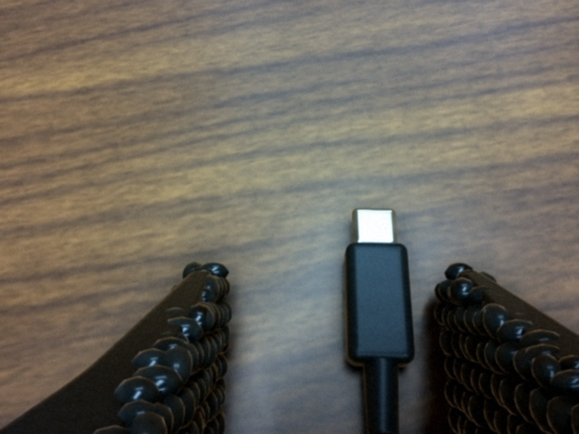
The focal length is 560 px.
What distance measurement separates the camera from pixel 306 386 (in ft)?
0.314

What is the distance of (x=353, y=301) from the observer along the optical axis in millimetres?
95

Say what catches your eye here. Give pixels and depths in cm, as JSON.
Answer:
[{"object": "black charging cable plug", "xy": [369, 338], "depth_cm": 9.2}]

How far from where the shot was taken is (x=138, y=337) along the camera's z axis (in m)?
0.062

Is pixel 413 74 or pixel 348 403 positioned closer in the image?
pixel 348 403

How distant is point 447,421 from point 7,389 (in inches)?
2.95

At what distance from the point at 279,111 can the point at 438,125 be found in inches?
1.33

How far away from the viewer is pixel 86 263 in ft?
0.344

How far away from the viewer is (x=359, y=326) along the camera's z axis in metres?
0.093

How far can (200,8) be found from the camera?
131mm

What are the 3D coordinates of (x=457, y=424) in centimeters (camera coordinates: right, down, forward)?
(2.5, 3.0, 8.2)

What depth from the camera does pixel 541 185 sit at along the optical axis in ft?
0.365

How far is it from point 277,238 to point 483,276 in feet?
0.129

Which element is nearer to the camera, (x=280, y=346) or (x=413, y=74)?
(x=280, y=346)

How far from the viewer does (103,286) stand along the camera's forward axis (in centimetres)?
10.3

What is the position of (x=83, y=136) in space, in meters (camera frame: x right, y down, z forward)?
(-0.043, -0.017, 0.116)

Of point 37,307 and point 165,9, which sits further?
point 165,9

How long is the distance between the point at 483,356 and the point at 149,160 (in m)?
0.075
